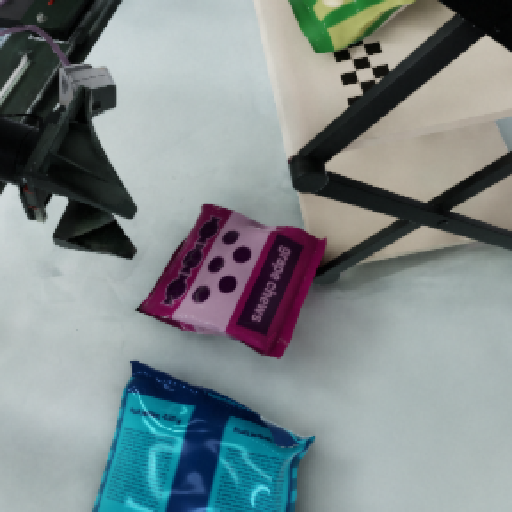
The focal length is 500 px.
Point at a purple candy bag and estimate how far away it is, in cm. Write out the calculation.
Location: (262, 306)
Edges: (212, 334), (250, 219)
Span in the image = sqrt((250 - 212)^2 + (334 - 219)^2) = 121 px
True span ≈ 12.5 cm
Depth = focal length * true span / span in the image = 500 * 12.5 / 121 = 51.7 cm
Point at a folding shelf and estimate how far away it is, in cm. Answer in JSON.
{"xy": [354, 139], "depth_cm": 33.1}
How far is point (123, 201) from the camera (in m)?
0.423
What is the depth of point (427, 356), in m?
0.505
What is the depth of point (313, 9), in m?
0.391
